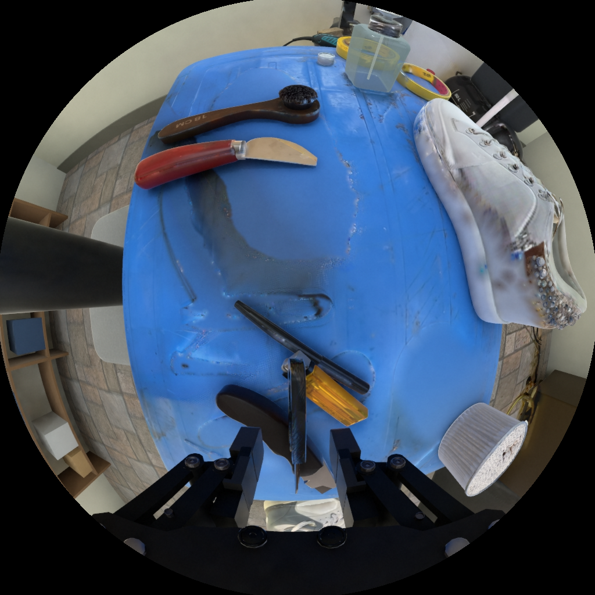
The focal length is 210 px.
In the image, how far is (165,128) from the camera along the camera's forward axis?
0.139 m

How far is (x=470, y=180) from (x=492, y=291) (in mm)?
100

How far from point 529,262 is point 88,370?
63.10 inches

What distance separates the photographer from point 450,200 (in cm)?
14.3

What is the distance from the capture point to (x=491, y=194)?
0.100 metres

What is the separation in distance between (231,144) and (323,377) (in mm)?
198

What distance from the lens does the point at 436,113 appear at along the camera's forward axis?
0.112 meters

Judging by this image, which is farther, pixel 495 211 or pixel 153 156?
pixel 153 156

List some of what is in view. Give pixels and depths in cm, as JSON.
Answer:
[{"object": "red handled knife", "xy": [195, 162], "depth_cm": 13.3}, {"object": "dark wooden shoe brush", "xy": [294, 111], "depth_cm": 14.0}, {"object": "white sneaker", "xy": [490, 233], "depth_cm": 11.5}, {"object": "pump bottle", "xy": [383, 79], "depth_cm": 13.1}, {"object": "yellow lighter", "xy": [321, 381], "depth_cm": 13.8}, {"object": "black thread snipper", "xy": [294, 392], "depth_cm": 11.8}]

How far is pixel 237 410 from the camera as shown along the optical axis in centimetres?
13.6

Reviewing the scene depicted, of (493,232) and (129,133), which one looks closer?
(493,232)

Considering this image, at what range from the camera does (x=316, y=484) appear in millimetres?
149

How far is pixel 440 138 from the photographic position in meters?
0.119

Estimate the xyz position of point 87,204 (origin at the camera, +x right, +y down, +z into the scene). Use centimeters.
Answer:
(-127.0, -56.4, 69.1)

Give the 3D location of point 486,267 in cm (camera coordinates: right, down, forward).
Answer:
(16.8, -2.7, 12.8)

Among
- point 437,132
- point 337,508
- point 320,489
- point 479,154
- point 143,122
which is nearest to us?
point 479,154

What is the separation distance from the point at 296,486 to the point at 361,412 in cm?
8.1

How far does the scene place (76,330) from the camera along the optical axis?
2.317ft
